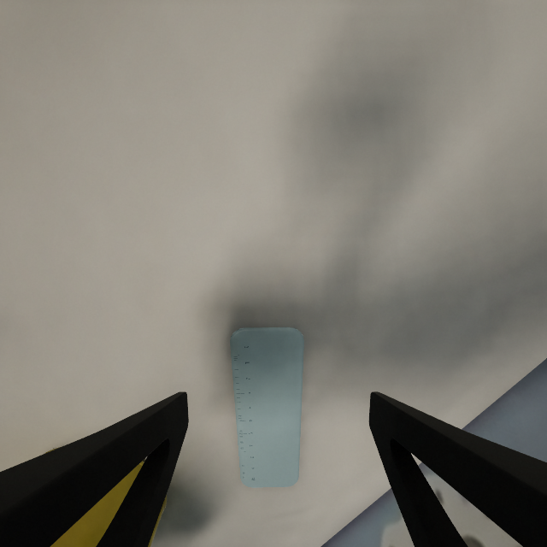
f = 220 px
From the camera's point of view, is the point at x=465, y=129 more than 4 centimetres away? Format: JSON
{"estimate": true}
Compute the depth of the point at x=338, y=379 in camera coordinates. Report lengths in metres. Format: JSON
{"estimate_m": 0.121}
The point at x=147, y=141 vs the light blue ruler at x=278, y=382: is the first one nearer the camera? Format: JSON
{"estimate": true}
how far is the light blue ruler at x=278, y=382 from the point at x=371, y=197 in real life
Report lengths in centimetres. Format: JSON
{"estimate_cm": 10.3}
